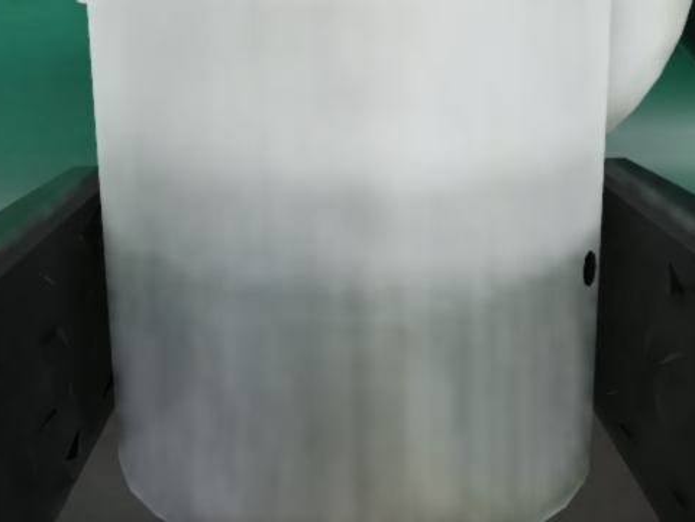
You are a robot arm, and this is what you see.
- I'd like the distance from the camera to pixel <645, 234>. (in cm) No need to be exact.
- Maybe 6 centimetres.
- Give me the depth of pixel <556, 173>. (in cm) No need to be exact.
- Somewhere near 5 centimetres.
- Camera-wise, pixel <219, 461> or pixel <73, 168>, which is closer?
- That would be pixel <219, 461>.
